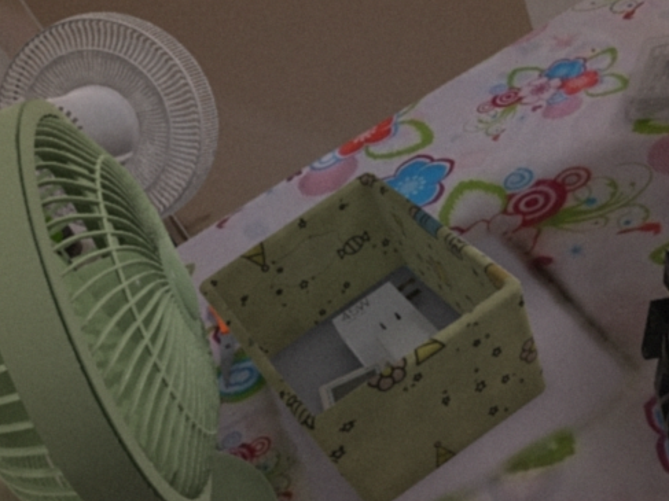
Looking through the camera, the light green desk fan near [98, 353] is about fifteen inches away.
Of the cartoon fabric storage box near [401, 404] and the spot at pixel [169, 452], the one nearer the lens is the spot at pixel [169, 452].
The distance between the lens and the spot at pixel [59, 122] is seventeen inches.
When the spot at pixel [329, 382] and the spot at pixel [176, 323] are compared by distance to the camera, the closer is the spot at pixel [176, 323].
Measured from the camera, the farther of the spot at pixel [301, 361] and the spot at pixel [210, 442] is the spot at pixel [301, 361].
The direct distance between the spot at pixel [329, 382] and the light green desk fan near [98, 353] works out to twelve inches.
Along the camera's viewing axis, the spot at pixel [151, 419] is sixteen inches out.
